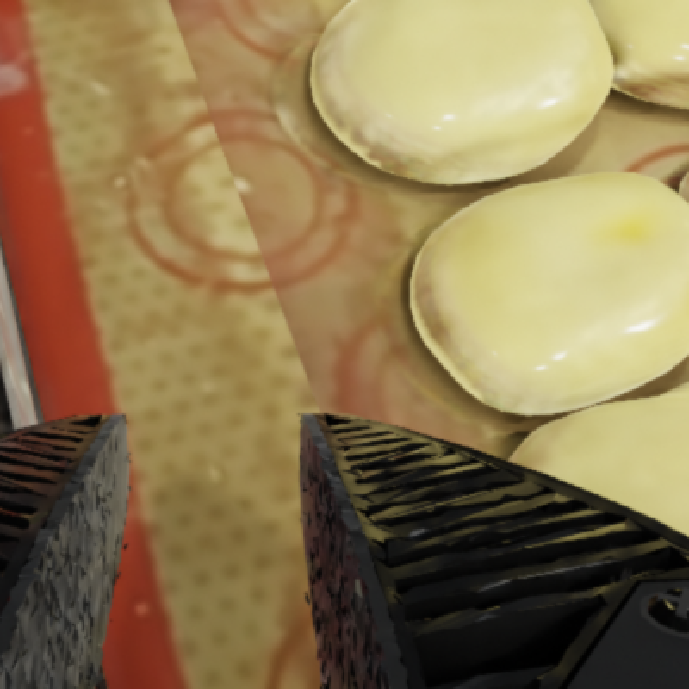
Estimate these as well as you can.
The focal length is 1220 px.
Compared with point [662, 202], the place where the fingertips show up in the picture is lower.
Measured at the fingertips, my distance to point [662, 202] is 126 mm.
